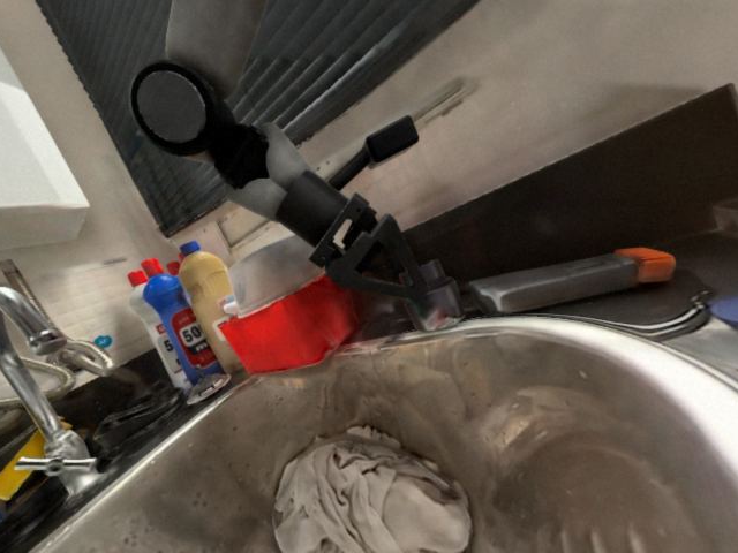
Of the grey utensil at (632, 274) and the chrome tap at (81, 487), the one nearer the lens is the grey utensil.
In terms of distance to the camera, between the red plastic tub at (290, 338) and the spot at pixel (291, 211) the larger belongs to the red plastic tub at (290, 338).
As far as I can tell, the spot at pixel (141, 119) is 17.4 cm from the camera.
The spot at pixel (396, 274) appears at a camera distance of 30.6 cm.
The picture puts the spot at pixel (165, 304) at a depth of 41.0 cm.
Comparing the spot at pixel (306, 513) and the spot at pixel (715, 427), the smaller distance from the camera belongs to the spot at pixel (715, 427).
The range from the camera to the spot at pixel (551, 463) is 19.4 cm.
